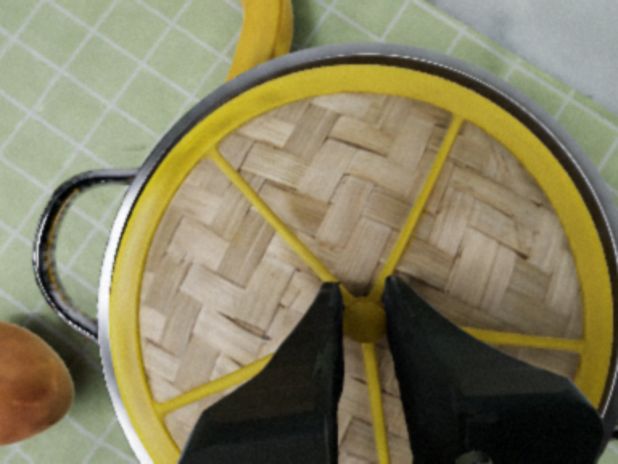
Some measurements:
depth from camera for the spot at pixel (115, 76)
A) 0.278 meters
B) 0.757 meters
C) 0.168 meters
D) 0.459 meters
A)
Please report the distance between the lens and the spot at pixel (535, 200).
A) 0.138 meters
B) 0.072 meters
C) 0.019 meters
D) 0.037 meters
A)
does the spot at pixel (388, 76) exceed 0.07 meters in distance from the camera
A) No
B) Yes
B)
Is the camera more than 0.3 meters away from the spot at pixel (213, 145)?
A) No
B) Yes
A)
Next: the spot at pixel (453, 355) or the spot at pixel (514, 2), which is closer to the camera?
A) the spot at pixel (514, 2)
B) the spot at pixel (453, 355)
B)
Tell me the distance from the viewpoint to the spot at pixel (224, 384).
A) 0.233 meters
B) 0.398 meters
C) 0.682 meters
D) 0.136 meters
D)
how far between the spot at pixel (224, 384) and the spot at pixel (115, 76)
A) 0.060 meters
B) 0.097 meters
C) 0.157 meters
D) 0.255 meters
D)
